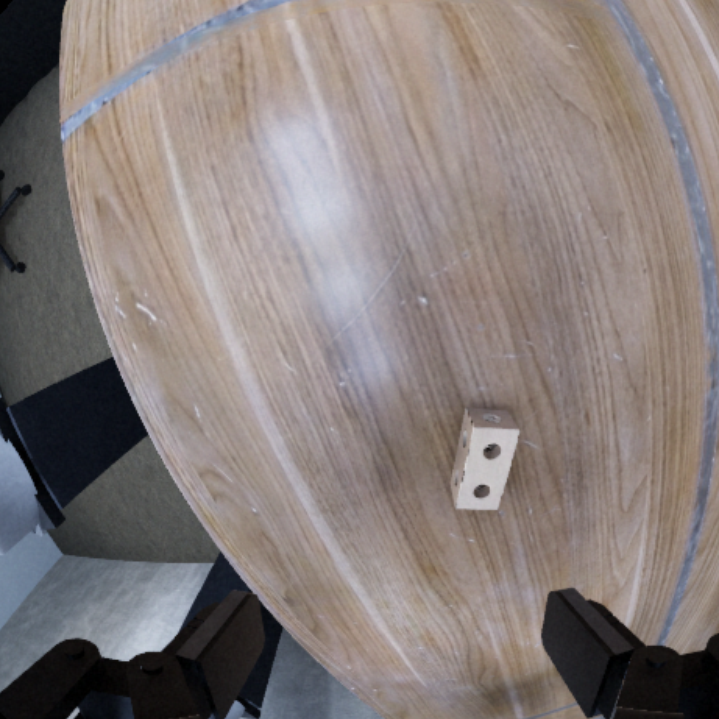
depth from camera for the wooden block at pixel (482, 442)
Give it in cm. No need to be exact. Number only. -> 20
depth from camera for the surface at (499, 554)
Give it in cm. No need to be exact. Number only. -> 26
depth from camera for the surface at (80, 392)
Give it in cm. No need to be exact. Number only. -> 42
